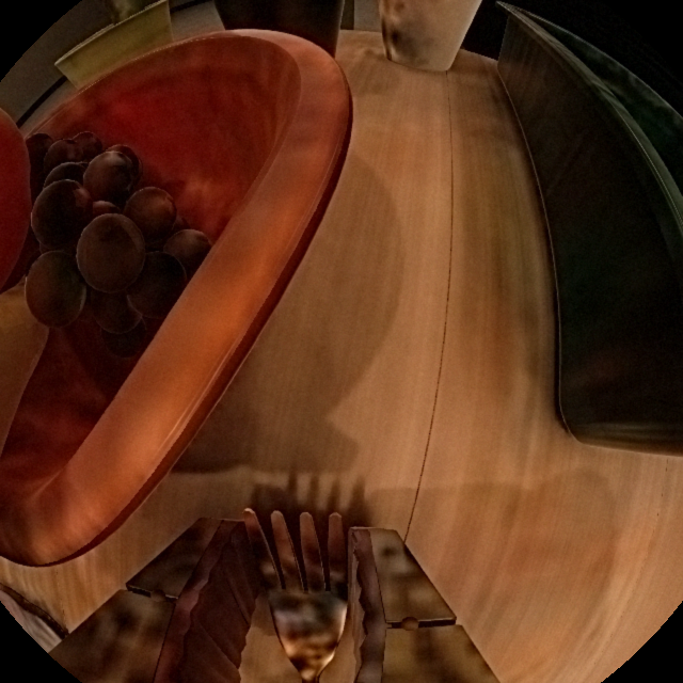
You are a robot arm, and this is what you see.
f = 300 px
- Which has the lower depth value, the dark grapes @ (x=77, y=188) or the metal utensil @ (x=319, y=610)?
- The dark grapes
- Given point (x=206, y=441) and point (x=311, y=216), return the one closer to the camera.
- Point (x=311, y=216)
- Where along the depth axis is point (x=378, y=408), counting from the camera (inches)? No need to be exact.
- 4 in
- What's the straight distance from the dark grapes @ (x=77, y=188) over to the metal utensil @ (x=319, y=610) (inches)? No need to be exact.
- 5 in
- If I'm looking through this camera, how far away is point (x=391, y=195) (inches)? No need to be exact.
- 4 in
